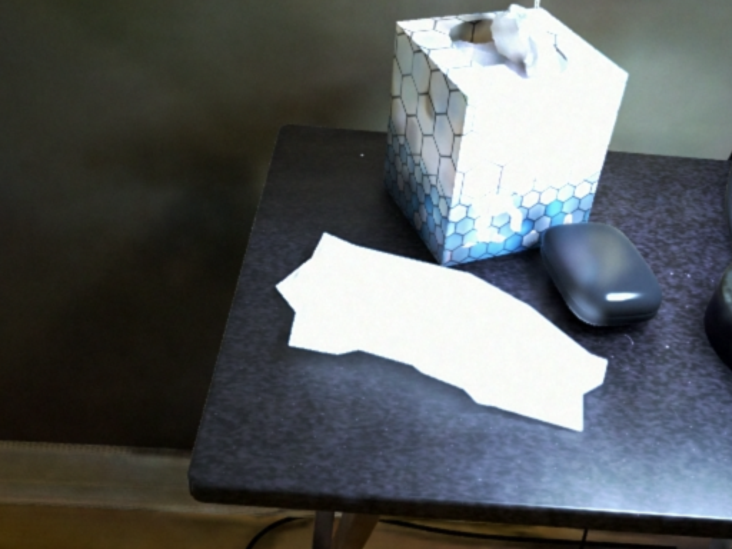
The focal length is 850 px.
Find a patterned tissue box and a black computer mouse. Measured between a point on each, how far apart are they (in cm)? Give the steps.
Patterned tissue box: pixel (472, 99), depth ≈ 48.9 cm
Black computer mouse: pixel (621, 289), depth ≈ 52.0 cm
Gap across the image ≈ 14.4 cm
Depth gap = 52.0 − 48.9 = 3.1 cm
Total distance = √(gap across the image² + depth gap²) = √(14.4² + 3.1²) = 14.7 cm
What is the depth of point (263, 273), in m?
0.553
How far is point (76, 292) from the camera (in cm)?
95.5
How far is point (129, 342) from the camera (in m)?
1.004
